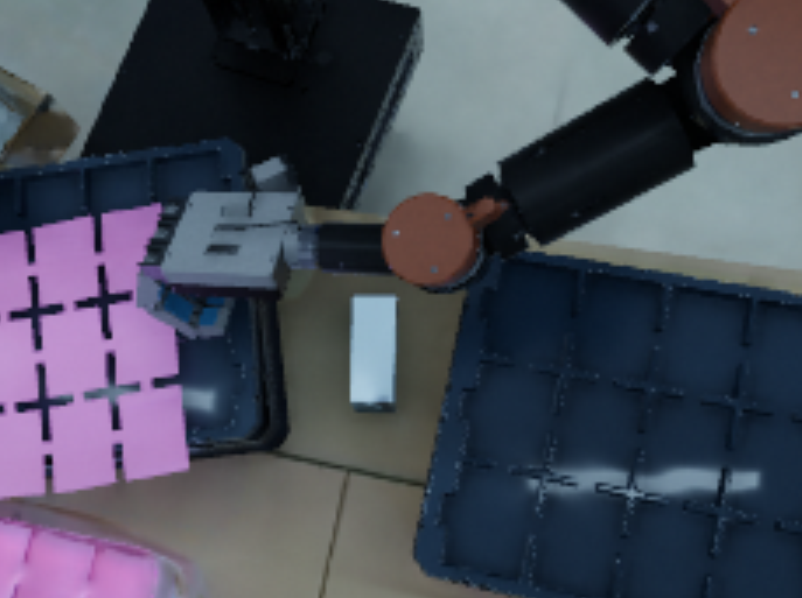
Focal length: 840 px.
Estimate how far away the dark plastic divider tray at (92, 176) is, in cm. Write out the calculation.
Physical size ≈ 11.6 cm
Opposite edges: (84, 157), (99, 255)
Size in the image = √((99 − 84)² + (255 − 157)²) = 99 px
Depth = focal length × physical size / size in the image = 840 × 11.6 / 99 = 98.4 cm
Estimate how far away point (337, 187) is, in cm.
150.6
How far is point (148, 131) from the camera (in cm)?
158.7
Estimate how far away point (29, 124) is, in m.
1.460
